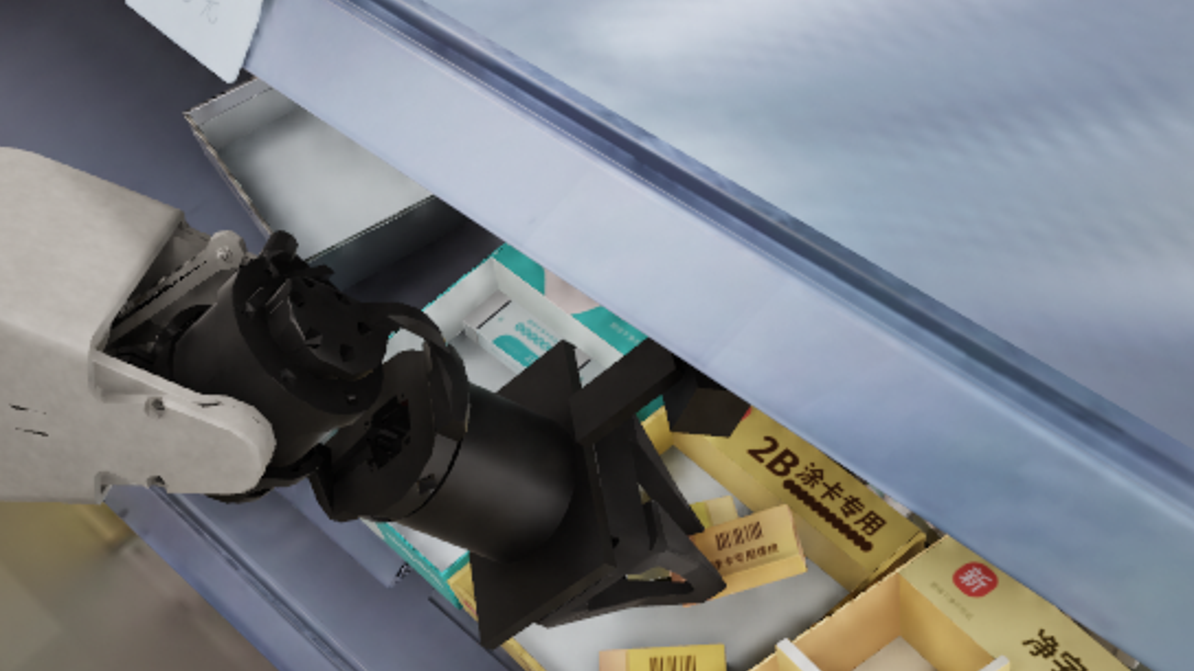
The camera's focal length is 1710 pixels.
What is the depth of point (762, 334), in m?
0.41
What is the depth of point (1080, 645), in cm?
62.9
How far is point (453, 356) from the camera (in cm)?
58.2
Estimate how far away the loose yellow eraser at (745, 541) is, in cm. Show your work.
True size ≈ 2.9 cm
Edges: (738, 517), (759, 585)
Apparent size = √((759 - 738)² + (585 - 517)²) = 71 px
Depth = focal length · true size / apparent size = 1710 · 2.9 / 71 = 69.8 cm
